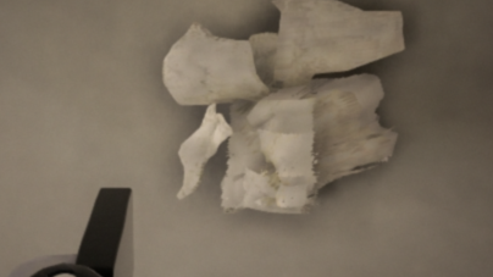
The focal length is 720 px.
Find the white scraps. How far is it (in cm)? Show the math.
Location: (341, 129)
Edge pixels: (179, 104), (378, 104)
Size in the image = 378 - 179 = 199 px
True size ≈ 6.0 cm
Depth = focal length * true size / size in the image = 720 * 6.0 / 199 = 21.7 cm
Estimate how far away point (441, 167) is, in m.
0.23
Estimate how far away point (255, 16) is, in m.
0.21
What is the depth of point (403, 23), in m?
0.21
